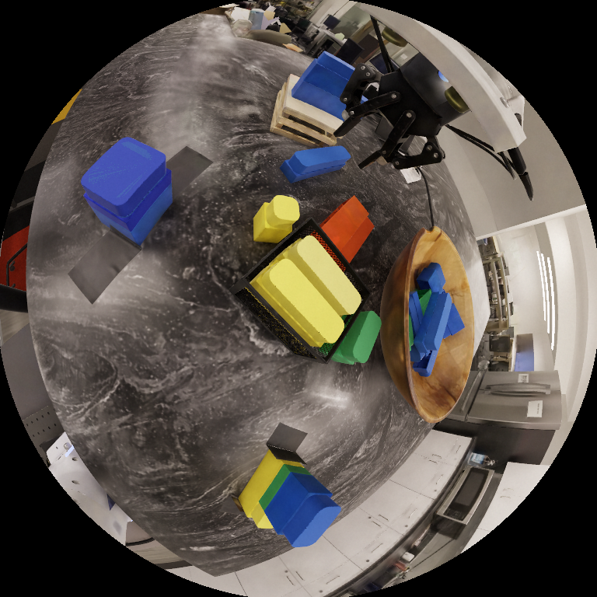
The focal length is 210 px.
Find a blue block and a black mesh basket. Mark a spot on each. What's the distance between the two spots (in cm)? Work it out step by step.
Blue block: at (295, 498), depth ≈ 12.7 cm
Black mesh basket: at (316, 356), depth ≈ 18.7 cm
Offset in the image plane ≈ 12.9 cm
Depth offset = 18.7 − 12.7 = 6.0 cm
Straight-line distance = √(offset in the image plane² + depth offset²) = √(12.9² + 6.0²) = 14.2 cm
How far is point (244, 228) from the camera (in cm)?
22.8
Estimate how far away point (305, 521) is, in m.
0.102
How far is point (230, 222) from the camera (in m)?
0.220
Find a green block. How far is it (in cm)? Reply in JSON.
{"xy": [285, 469], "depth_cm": 16.5}
